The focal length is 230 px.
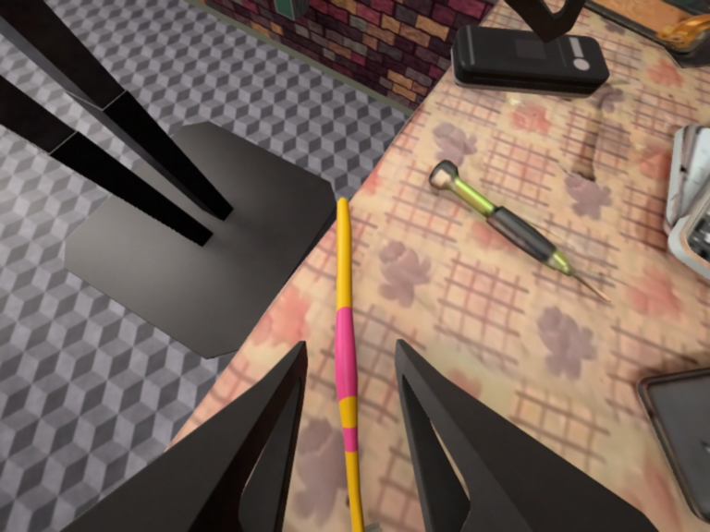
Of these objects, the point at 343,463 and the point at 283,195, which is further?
the point at 283,195

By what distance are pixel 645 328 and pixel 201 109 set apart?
1.571 meters

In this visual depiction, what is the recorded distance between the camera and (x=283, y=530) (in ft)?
0.341

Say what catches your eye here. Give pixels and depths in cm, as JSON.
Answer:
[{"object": "white smartphone", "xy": [696, 152], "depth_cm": 16.9}, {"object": "black rounded slab", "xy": [568, 49], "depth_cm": 18.3}, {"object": "black phone", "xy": [564, 90], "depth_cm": 18.5}]

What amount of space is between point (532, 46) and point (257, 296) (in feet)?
2.128

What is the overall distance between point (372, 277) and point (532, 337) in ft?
0.330

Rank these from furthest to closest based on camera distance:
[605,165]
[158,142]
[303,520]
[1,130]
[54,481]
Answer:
[1,130] > [54,481] > [158,142] > [605,165] > [303,520]

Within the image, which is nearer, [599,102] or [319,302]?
[319,302]

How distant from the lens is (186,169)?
49.6cm

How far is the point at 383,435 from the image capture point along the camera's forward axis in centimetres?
11.6

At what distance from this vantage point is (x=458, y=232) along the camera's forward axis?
151 mm

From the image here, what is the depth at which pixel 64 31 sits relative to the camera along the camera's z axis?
0.278 m

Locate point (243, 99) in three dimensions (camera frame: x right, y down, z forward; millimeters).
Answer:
(-562, -842, 1143)

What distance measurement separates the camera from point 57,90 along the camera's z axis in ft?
3.653

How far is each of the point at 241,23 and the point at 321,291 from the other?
1913mm

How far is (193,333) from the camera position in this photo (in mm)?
582

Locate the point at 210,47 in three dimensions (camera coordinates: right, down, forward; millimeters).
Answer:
(-791, -1196, 1240)

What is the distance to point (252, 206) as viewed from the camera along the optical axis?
2.269 feet
